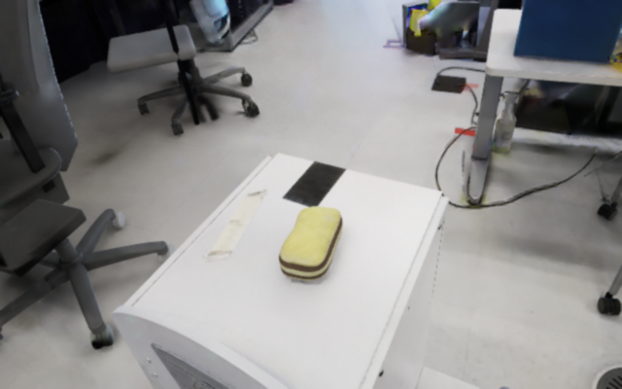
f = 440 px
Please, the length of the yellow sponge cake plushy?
roughly 8.2 cm
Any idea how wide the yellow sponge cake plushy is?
roughly 5.1 cm
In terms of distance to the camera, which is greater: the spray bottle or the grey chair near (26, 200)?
the spray bottle
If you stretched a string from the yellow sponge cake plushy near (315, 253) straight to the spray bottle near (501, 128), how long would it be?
roughly 176.6 cm
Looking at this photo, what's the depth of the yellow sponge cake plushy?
roughly 42.3 cm
